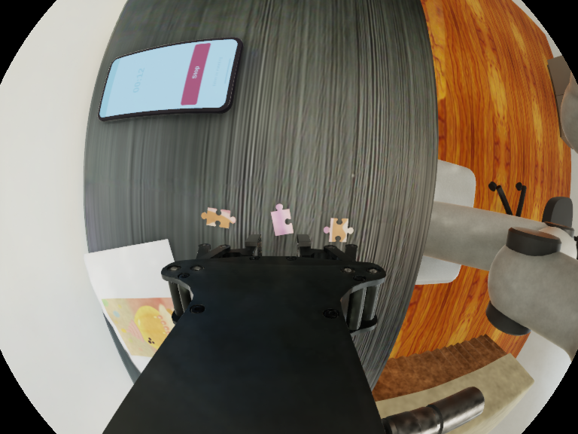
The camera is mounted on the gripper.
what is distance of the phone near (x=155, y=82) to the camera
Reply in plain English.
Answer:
I'd estimate 15.2 cm.
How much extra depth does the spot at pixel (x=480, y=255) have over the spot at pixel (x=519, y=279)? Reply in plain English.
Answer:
It's 24.2 cm deeper.
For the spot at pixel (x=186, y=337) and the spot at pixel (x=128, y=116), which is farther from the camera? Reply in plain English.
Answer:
The spot at pixel (x=128, y=116) is further.
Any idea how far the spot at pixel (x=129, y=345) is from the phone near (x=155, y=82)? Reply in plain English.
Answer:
roughly 32.6 cm
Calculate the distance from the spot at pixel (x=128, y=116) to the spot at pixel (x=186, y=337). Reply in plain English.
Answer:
Roughly 21.7 cm.
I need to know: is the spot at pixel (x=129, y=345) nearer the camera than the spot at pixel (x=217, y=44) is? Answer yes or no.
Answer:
no
